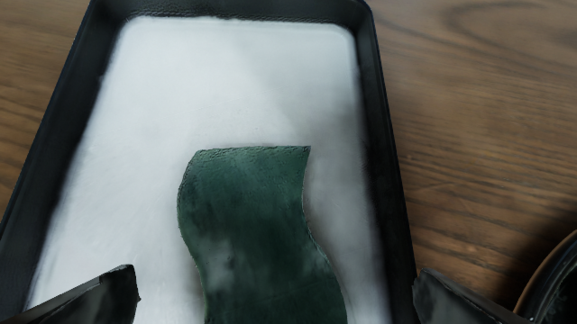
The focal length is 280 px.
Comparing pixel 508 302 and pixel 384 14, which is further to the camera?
pixel 384 14

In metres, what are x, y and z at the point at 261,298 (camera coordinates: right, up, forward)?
(-0.012, -0.061, 0.125)

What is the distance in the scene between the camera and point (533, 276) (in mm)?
152

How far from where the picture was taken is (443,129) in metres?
0.206

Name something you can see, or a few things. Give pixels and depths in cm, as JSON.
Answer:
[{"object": "green sponge", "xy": [294, 275], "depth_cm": 13.0}]

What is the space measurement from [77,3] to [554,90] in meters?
0.401

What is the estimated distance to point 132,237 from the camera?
148 mm

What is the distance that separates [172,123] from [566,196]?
0.871ft

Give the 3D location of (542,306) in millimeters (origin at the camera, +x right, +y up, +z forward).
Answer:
(126, -72, 139)

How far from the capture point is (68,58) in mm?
161

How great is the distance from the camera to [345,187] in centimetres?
16.5

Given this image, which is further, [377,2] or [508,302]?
[377,2]

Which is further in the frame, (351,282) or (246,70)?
(246,70)

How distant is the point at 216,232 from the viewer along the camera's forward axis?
0.444 ft

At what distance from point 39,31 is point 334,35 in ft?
0.766

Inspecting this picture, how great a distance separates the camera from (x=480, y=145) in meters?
0.203

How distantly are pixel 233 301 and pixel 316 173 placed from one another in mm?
81

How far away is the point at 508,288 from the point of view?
16.5 centimetres
